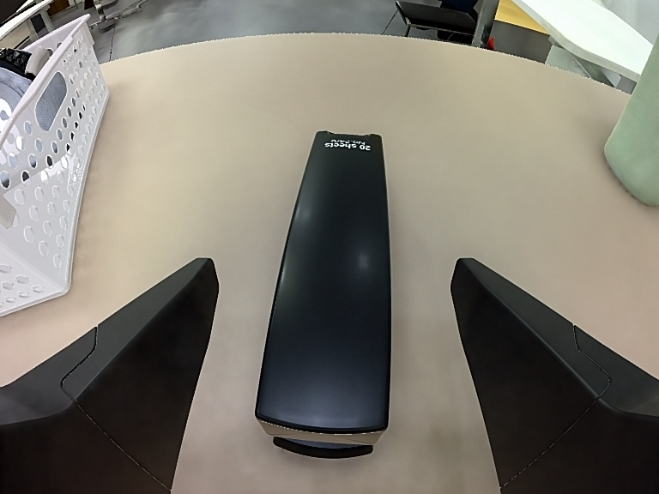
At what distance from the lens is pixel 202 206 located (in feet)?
0.502

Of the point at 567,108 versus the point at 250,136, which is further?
the point at 567,108

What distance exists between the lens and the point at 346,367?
63 mm

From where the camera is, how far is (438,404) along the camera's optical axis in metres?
0.107

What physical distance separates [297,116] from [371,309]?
0.495 ft

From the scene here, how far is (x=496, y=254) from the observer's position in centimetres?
13.8

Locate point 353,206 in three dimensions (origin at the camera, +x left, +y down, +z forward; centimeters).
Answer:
(-0.7, -1.2, 9.2)

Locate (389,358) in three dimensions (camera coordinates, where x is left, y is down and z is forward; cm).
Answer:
(-1.2, 2.3, 6.5)

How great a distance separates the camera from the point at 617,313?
0.393 feet

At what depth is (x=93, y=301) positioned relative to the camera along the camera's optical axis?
0.415 feet

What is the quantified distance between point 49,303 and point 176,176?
0.325ft

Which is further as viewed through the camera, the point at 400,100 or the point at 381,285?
the point at 400,100

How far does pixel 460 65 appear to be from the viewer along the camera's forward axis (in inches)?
8.94

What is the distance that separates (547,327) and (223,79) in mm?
246

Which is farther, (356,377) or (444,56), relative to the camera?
(444,56)

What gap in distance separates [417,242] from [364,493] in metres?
0.104

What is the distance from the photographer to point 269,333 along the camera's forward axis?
0.068 metres
